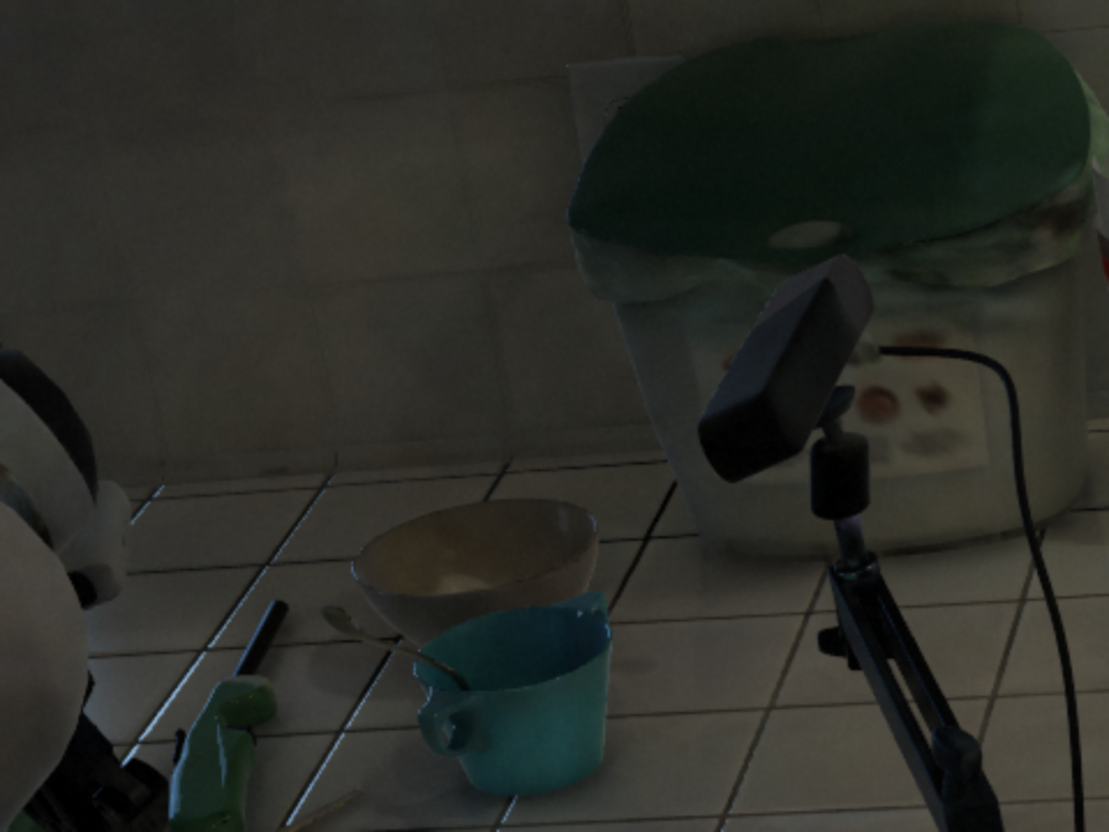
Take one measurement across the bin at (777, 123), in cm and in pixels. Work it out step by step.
Real span ≈ 27.6 cm
Edges: (580, 173), (1090, 117)
Span in pixels = √((1090 − 580)² + (173 − 117)²) = 513 px
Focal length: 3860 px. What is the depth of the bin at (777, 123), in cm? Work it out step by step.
Depth = focal length × real span / span in pixels = 3860 × 27.6 / 513 = 207.7 cm
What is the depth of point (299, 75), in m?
2.228
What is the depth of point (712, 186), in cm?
201.9
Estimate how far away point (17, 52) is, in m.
2.257
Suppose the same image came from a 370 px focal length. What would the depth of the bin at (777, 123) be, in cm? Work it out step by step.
Depth = focal length × real span / span in pixels = 370 × 27.6 / 513 = 19.9 cm
